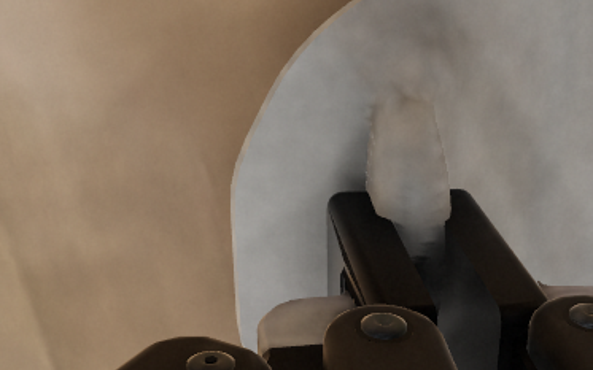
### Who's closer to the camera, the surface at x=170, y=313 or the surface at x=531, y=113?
the surface at x=531, y=113

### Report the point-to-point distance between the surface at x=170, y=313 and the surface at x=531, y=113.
around 8.1 centimetres

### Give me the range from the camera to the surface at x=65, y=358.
around 23.2 centimetres

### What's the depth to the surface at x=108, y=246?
around 22.5 centimetres

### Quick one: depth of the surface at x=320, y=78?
around 16.4 centimetres

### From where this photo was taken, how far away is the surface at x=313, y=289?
around 17.3 centimetres

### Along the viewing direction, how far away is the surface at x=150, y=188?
around 22.1 centimetres

